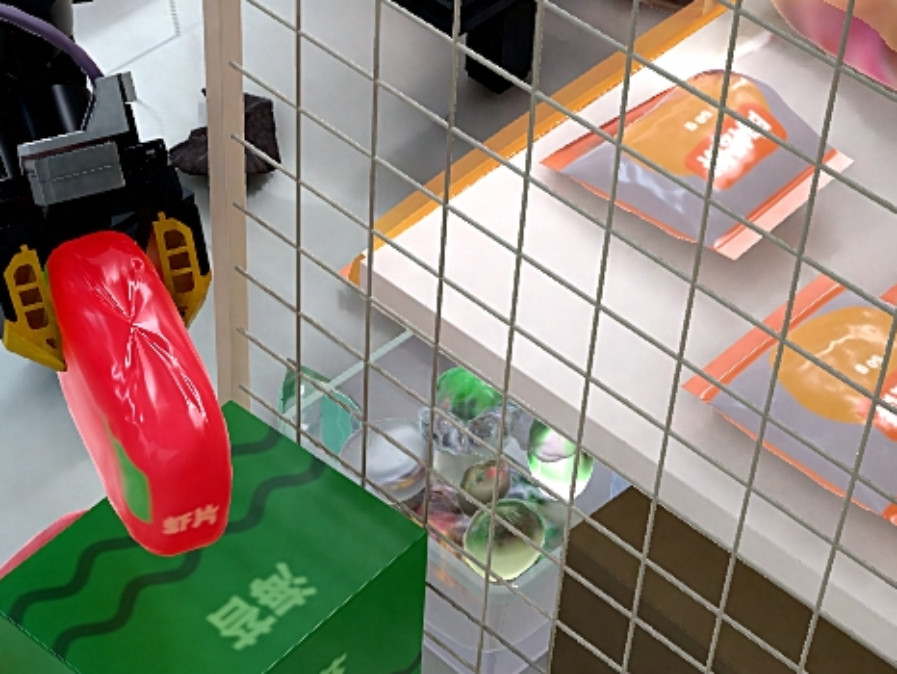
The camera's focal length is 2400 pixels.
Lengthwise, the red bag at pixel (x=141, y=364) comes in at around 0.6 ft.
